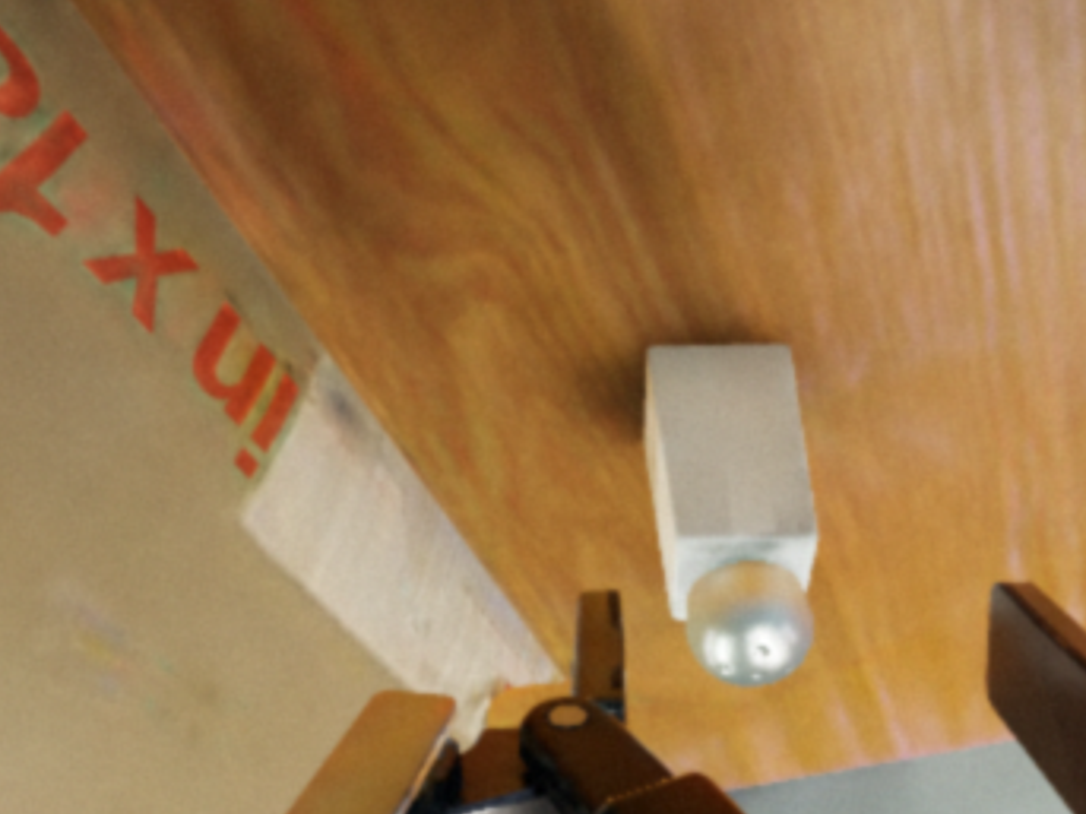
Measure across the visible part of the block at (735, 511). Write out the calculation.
True size: about 3.4 cm
Edge pixels: (658, 523), (812, 500)
Size in the image = sqrt((812 - 658)^2 + (523 - 500)^2) = 156 px
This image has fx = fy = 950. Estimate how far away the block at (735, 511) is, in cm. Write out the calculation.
Distance from the camera = focal length * true size / size in the image = 950 * 3.4 / 156 = 20.7 cm
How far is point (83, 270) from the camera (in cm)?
20.4
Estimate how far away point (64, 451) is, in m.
0.19
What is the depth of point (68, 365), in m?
0.20
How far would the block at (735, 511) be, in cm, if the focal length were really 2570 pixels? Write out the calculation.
Distance from the camera = focal length * true size / size in the image = 2570 * 3.4 / 156 = 56.0 cm
